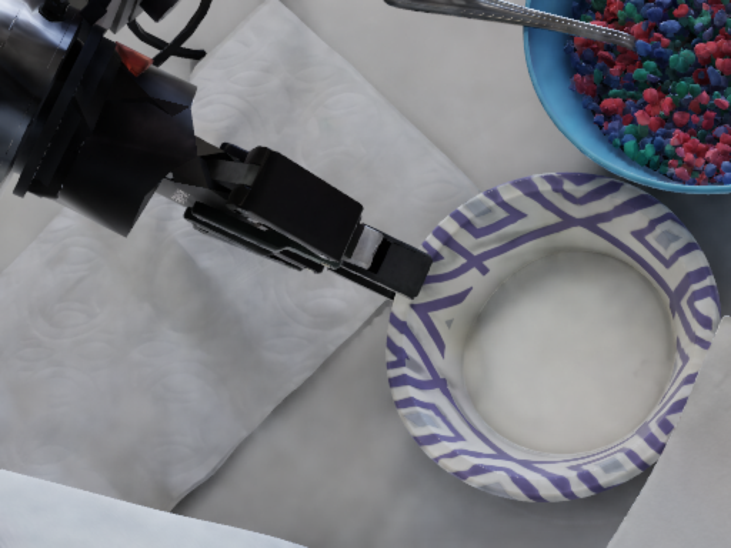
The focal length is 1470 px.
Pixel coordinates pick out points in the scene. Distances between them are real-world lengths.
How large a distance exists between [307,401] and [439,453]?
0.096m

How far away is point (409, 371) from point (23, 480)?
254mm

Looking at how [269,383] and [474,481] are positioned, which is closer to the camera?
[474,481]

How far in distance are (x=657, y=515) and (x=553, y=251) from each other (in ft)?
0.657

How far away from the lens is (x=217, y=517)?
2.346 feet

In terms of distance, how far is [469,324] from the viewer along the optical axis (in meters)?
0.693

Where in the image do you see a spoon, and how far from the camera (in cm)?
[520, 12], 65.7 cm

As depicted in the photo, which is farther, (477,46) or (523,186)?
(477,46)

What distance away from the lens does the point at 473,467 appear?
0.637m

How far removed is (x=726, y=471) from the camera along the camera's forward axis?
1.674 ft

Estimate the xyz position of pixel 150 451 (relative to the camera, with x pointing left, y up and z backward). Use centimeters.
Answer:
(10.7, -8.9, -73.4)

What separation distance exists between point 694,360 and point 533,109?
0.546 ft

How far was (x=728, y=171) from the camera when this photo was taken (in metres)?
0.627

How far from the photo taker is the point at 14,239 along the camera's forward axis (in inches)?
32.07

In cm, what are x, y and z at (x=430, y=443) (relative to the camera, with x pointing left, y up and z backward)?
(-2.9, -7.4, -64.7)

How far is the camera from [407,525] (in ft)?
2.223

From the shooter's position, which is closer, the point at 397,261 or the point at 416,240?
the point at 397,261

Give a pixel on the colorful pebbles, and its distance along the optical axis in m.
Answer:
(620,130), 0.657 m

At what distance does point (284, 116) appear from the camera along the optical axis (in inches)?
30.37
